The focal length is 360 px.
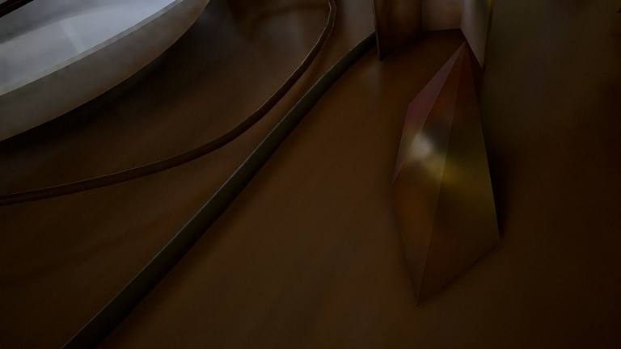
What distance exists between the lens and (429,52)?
0.429ft

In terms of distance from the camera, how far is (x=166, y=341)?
0.07 metres

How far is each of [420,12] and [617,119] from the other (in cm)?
7.4

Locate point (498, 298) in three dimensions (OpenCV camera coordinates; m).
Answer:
(0.035, 0.023, 0.066)

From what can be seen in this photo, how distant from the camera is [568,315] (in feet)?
0.20

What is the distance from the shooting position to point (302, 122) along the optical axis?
11.6cm

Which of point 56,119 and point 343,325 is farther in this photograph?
point 56,119

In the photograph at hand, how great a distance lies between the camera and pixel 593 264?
0.07m

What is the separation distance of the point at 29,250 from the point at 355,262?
0.297 feet

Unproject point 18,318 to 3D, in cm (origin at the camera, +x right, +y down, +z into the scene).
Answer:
(-6.9, 3.4, 8.4)

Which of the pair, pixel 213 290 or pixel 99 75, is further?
pixel 99 75

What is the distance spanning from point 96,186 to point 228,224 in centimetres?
3.7

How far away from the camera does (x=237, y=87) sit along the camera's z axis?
14.0cm

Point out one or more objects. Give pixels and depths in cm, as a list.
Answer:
- faceted pointed ornament (436, 146): 8.4 cm

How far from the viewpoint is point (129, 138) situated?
129mm

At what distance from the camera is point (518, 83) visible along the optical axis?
0.11 metres

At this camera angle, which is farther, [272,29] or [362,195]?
[272,29]

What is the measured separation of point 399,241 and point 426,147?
24 millimetres
